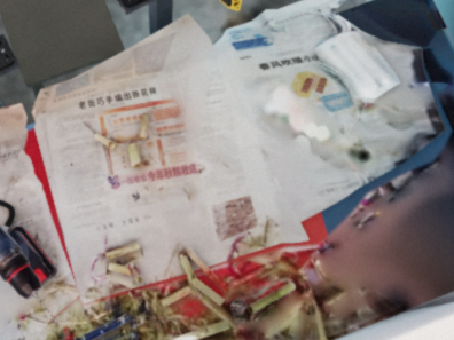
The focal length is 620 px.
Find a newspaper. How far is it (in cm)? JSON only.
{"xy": [290, 96], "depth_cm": 128.0}
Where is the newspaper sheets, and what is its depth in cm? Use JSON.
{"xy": [197, 175], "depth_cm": 123.8}
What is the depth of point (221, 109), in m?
1.275
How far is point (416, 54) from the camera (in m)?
1.301
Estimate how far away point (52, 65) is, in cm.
164.1
